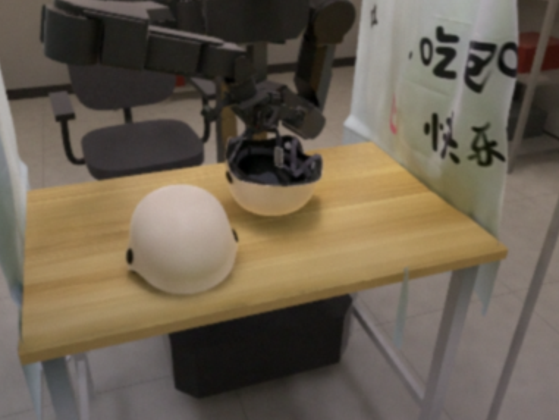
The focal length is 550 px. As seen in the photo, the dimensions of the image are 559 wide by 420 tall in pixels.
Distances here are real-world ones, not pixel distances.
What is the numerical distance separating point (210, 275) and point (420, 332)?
1223 millimetres

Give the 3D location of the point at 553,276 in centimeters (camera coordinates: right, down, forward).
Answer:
(114.8, 27.9, 237.1)

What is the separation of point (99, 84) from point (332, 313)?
1.385m

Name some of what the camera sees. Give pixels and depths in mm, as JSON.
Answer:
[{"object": "cream helmet", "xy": [172, 243], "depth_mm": 1039}]

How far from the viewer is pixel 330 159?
1598 mm

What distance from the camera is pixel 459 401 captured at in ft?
5.898

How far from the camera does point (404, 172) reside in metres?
1.537

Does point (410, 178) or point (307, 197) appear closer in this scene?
point (307, 197)

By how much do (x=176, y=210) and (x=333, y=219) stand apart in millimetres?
415

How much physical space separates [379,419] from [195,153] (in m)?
1.188

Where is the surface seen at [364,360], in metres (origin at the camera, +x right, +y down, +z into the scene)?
(0.293, 0.520, 1.934)

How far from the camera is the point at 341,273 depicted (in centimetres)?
114.1

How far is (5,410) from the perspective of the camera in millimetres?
1702

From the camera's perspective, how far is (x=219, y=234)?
1.082 m

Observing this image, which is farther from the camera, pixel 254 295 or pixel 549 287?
pixel 549 287

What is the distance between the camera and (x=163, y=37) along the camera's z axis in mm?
1022

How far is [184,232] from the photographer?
1046mm

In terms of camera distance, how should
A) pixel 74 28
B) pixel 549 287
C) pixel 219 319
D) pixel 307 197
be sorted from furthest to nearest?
pixel 549 287, pixel 307 197, pixel 219 319, pixel 74 28
